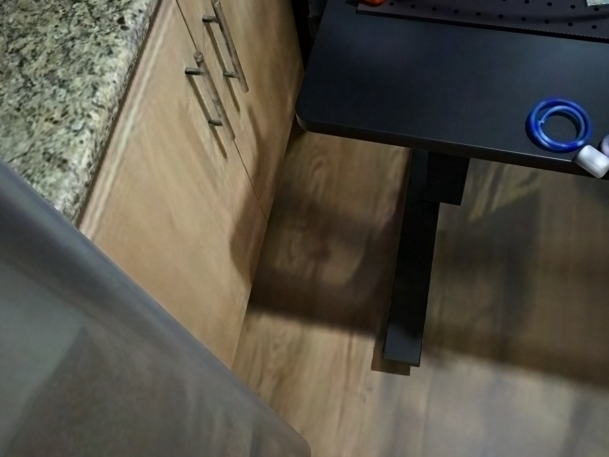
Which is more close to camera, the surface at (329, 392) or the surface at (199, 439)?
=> surface at (199, 439)
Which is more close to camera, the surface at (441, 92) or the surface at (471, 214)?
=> surface at (441, 92)
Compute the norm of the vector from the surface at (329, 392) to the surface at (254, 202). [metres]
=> 0.44
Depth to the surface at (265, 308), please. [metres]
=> 1.51
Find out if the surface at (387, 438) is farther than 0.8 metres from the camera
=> Yes.
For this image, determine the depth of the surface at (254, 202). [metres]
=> 1.35
